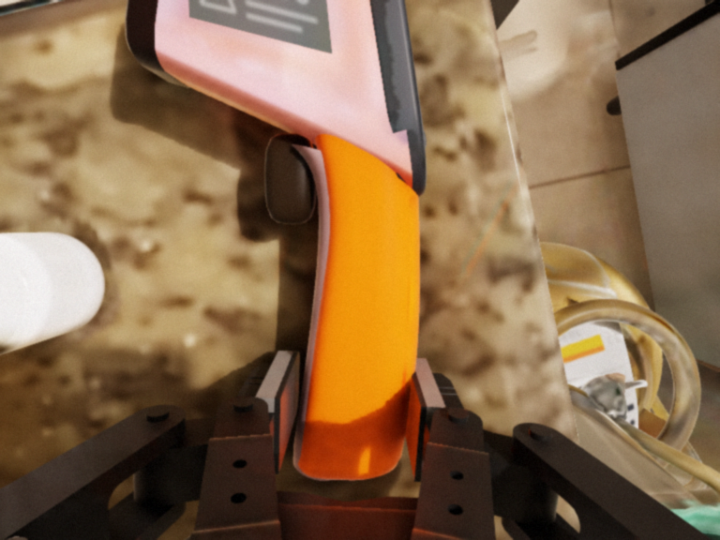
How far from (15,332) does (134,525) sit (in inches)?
2.54

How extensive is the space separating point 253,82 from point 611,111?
1084mm

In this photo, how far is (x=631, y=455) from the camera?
0.414 metres

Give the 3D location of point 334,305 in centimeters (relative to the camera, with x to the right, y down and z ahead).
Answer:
(-0.7, 1.0, 12.7)

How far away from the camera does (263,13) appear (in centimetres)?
11.2

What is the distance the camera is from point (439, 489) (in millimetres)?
77

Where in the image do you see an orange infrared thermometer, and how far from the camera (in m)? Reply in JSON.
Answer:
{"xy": [363, 72], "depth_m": 0.114}

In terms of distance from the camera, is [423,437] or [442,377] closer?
[423,437]

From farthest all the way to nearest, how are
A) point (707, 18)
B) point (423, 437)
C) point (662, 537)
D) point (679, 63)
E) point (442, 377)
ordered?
1. point (679, 63)
2. point (707, 18)
3. point (442, 377)
4. point (423, 437)
5. point (662, 537)

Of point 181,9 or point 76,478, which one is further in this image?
point 181,9

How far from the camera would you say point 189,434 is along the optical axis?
0.107 metres

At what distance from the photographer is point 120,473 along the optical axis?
88mm

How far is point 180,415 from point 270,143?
76 mm

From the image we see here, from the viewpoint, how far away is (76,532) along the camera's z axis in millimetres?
80

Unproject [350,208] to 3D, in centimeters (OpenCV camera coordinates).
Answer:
(-0.3, -1.7, 12.3)

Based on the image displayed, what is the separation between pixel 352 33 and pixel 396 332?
0.079 metres

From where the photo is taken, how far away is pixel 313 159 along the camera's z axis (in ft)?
0.407

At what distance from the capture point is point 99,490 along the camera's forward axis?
84 mm
